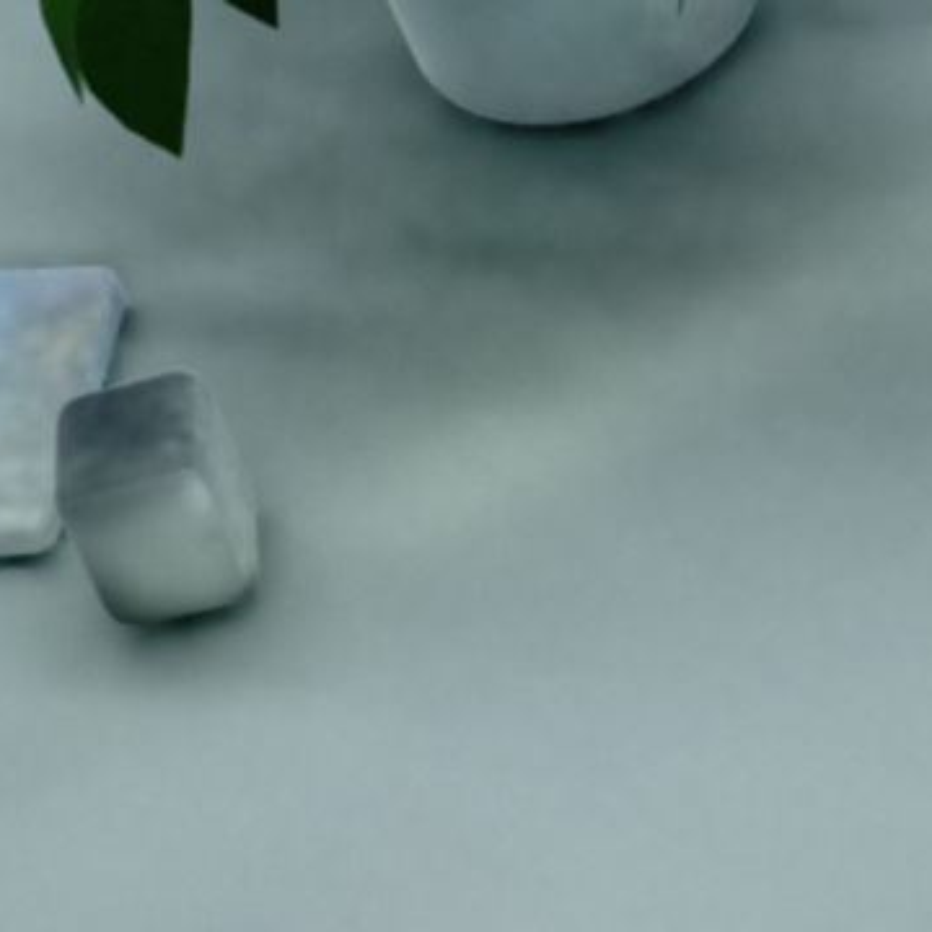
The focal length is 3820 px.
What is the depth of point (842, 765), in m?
1.071
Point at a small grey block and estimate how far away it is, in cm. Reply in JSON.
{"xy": [138, 542], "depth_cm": 114.7}
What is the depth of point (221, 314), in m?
1.276
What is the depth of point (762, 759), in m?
1.080
